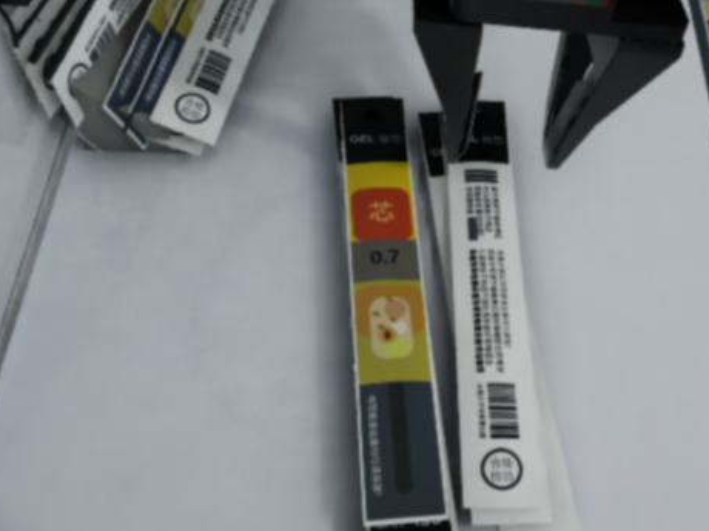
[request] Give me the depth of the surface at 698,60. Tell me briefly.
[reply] Depth: 0.405 m.
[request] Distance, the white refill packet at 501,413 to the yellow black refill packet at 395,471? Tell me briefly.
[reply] Around 0.043 m, point to point.
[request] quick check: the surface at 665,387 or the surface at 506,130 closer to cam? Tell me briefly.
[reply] The nearer one is the surface at 665,387.
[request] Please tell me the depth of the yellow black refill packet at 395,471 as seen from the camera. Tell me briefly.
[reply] Roughly 0.280 m from the viewpoint.
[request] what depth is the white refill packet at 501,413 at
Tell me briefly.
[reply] 0.298 m, roughly.
